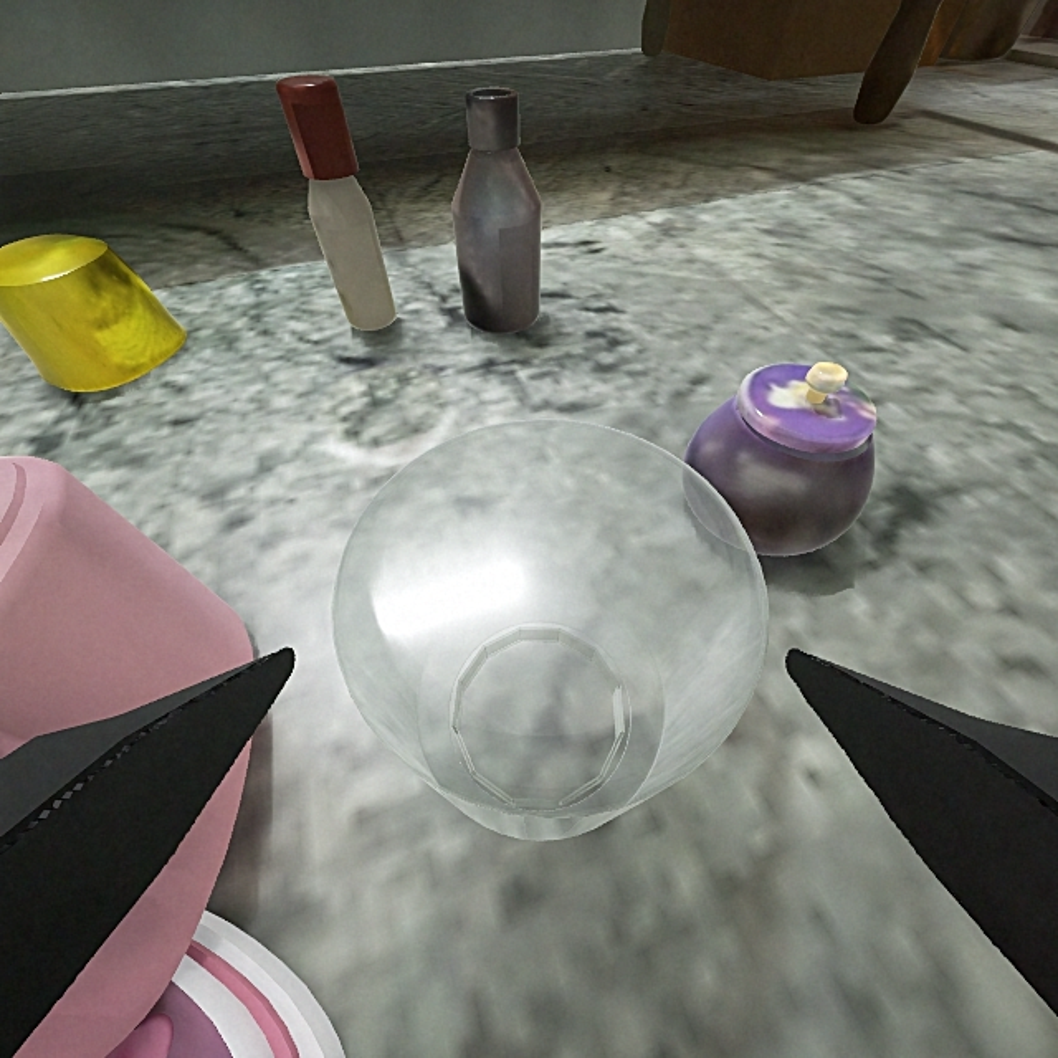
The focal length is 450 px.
What's the depth to the red capped bottle located at 374,301? 36.3 centimeters or so.
What's the depth to the clear round container located at 506,599? 8.5 centimeters or so.
What's the depth to the dark bottle located at 491,263? 33.1 centimeters or so.
What's the depth to the yellow container located at 88,338? 31.7 centimeters or so.
How far apart are the red capped bottle located at 374,301 and the clear round container located at 506,599 in real space, point to point? 36.2 centimeters
I'd like to know the width of the dark bottle located at 491,263. Somewhere near 6.3 centimeters.
The red capped bottle located at 374,301: how wide? About 4.3 centimeters across.
